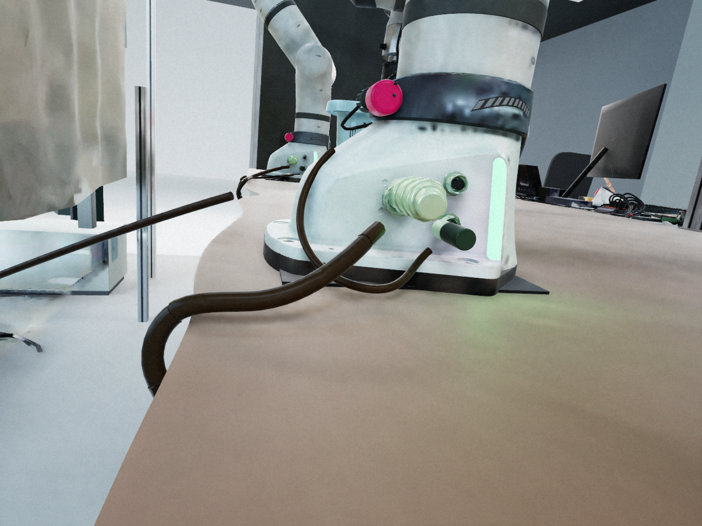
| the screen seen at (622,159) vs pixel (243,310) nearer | pixel (243,310) |
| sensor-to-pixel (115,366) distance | 1530 millimetres |
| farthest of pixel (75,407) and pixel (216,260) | pixel (75,407) |
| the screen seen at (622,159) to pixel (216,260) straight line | 1835 millimetres |
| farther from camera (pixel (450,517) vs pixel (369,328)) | pixel (369,328) |
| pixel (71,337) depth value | 1702 millimetres |
